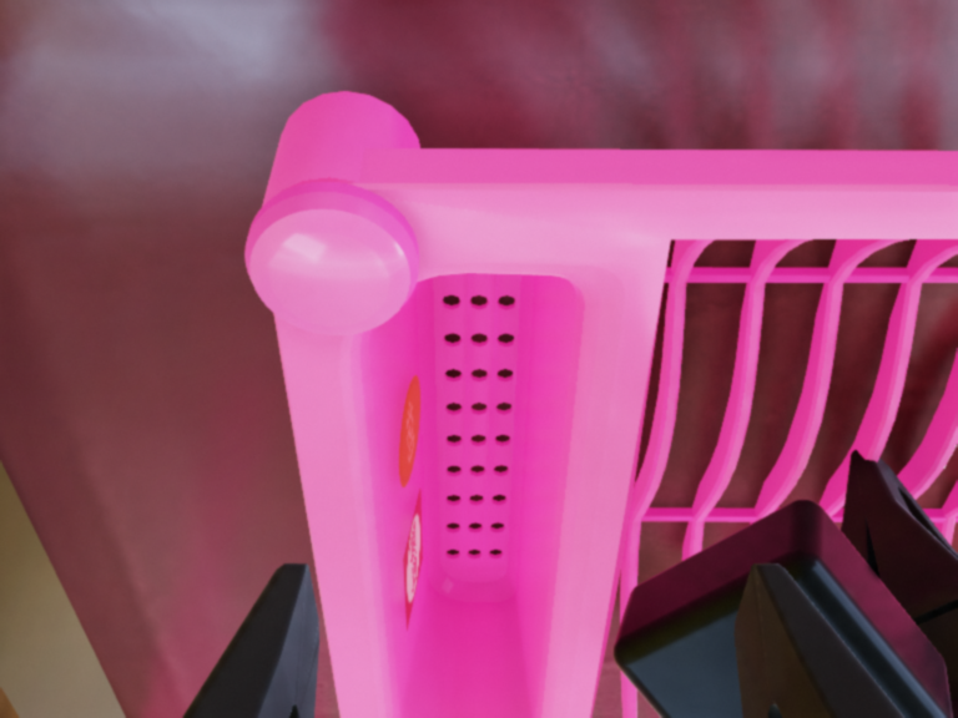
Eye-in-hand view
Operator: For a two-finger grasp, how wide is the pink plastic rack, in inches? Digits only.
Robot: 1.1
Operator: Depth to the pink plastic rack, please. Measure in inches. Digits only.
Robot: 6.7
